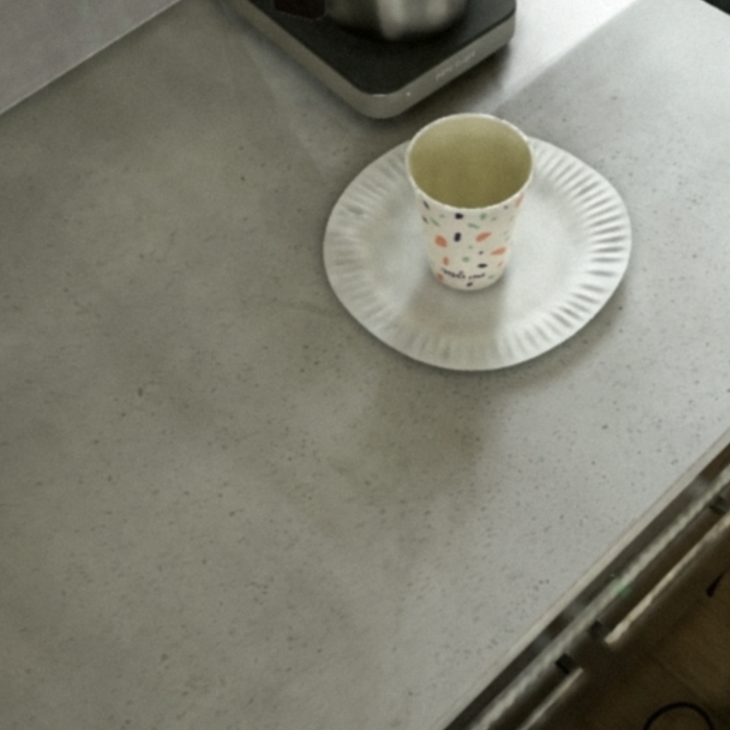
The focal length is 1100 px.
- the cup at (473, 225) long side: 4.9 in.
- grip width for the cup at (473, 225): 3.3 in.
- the cup at (473, 225) distance from viewpoint: 29.3 in.
